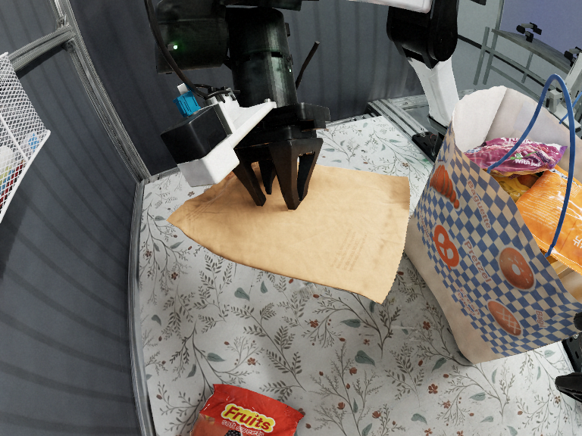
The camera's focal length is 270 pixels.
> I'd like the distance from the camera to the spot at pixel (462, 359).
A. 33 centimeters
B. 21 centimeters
A
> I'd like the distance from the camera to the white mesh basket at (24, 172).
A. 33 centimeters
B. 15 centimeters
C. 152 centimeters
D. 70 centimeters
B
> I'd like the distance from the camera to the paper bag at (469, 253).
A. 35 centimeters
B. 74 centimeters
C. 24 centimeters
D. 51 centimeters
C
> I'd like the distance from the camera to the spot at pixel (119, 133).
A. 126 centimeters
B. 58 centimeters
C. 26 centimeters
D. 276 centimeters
B
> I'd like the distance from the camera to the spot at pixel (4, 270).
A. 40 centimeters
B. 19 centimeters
B
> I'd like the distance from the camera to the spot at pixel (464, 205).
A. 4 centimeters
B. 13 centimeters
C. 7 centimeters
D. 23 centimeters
D
